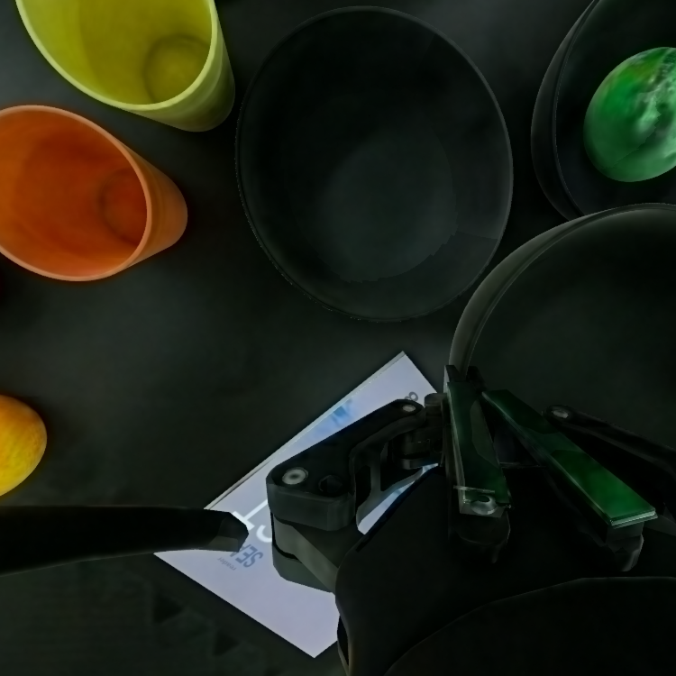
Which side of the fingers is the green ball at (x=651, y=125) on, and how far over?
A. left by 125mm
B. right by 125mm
B
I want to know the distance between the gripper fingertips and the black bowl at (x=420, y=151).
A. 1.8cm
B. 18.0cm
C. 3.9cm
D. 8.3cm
B
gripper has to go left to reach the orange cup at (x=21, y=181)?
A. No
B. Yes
B
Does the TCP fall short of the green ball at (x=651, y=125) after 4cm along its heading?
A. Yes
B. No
A
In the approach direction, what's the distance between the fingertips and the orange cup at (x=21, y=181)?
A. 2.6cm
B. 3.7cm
A
